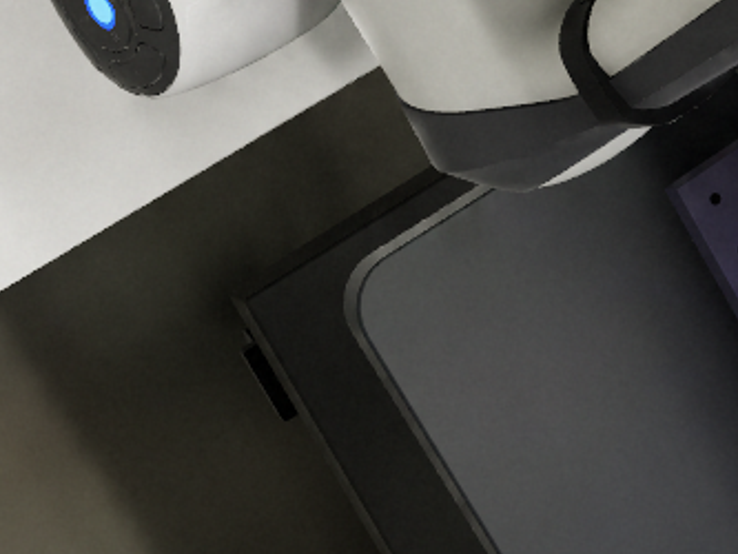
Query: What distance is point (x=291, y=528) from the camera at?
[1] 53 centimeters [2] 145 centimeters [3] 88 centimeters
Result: 2
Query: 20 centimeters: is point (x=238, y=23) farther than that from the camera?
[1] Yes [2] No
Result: 1
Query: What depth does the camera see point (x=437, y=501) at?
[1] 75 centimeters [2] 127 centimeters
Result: 2
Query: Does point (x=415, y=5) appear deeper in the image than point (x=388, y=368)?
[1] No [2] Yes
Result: 1
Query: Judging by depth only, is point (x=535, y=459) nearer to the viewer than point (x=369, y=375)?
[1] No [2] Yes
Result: 2
